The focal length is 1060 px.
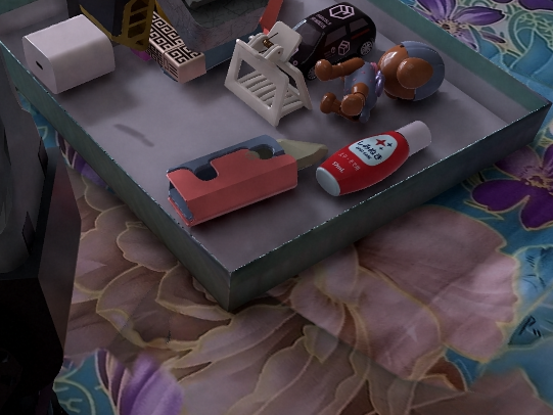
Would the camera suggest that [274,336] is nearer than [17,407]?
No

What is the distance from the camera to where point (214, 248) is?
1.902 feet

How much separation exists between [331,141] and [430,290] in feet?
0.418

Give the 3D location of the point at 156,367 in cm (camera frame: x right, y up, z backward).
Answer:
(-5.9, -7.9, -52.2)

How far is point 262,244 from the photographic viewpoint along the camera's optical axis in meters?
0.583

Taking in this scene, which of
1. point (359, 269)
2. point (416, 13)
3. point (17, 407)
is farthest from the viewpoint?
point (416, 13)

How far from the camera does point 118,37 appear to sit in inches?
22.57

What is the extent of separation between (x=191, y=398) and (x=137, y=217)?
0.430 feet

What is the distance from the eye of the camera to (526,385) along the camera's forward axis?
0.515 meters

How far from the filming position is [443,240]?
59.1cm

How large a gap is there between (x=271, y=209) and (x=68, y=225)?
21.7cm

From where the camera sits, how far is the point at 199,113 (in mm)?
663

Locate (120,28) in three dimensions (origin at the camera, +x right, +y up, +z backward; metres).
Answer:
(-0.083, 0.096, -0.567)

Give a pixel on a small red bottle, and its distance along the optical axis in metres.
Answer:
[346, 166], 0.604 metres

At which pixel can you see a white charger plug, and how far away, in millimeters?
(65, 52), 661 millimeters

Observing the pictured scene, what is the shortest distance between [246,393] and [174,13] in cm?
18.6

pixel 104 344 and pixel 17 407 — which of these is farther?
pixel 104 344

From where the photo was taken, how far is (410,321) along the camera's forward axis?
1.799 feet

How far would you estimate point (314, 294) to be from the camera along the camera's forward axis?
560 millimetres
